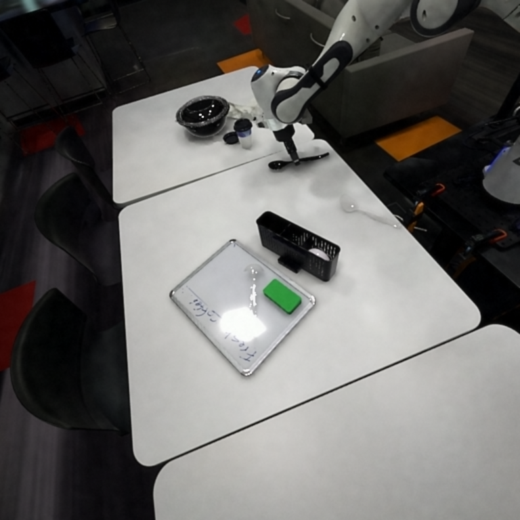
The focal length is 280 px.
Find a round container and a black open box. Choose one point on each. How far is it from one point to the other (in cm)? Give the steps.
Round container: pixel (212, 110), depth ≈ 124.8 cm
Black open box: pixel (272, 237), depth ≈ 81.8 cm
Difference in the image plane ≈ 64.9 cm
Depth difference = 124.8 - 81.8 = 43.0 cm
Total distance = sqrt(difference in the image plane^2 + depth difference^2) = sqrt(64.9^2 + 43.0^2) = 77.9 cm
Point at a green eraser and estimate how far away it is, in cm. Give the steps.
Pixel: (282, 298)
Edge pixels: (268, 284), (297, 308)
Span in the image = sqrt((297 - 268)^2 + (308 - 284)^2) = 38 px
Physical span ≈ 10.5 cm
Depth = focal length * physical span / span in the image = 280 * 10.5 / 38 = 77.4 cm
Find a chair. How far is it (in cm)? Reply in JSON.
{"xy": [49, 340], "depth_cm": 85.8}
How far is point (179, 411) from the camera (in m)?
0.684
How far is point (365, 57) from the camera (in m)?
1.788
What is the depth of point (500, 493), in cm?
52.3
